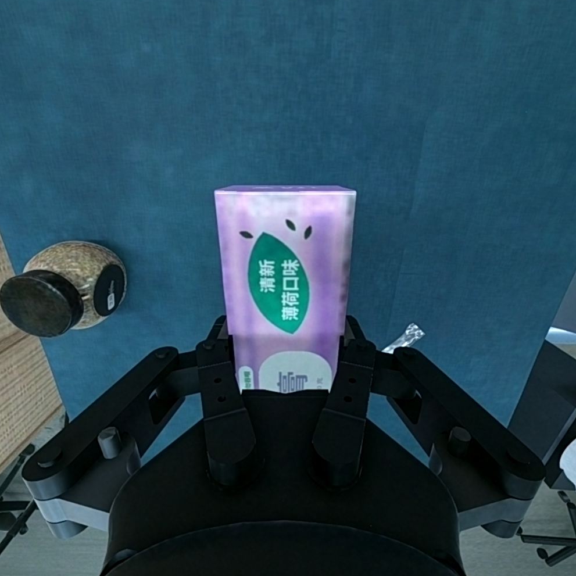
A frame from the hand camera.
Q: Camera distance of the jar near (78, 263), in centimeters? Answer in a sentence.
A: From the lens, the jar near (78, 263) is about 28.1 centimeters away.
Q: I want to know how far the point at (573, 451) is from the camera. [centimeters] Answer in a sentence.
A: In this image, the depth of the point at (573, 451) is roughly 43.6 centimeters.
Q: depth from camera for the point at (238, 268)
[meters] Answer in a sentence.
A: In this image, the depth of the point at (238, 268) is roughly 0.120 meters.
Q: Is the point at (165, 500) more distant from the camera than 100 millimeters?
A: Nope.
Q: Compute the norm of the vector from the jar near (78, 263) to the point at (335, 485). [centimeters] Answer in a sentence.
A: The distance of the jar near (78, 263) from the point at (335, 485) is about 31.5 centimeters.
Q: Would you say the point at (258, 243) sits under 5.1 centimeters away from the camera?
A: Nope.
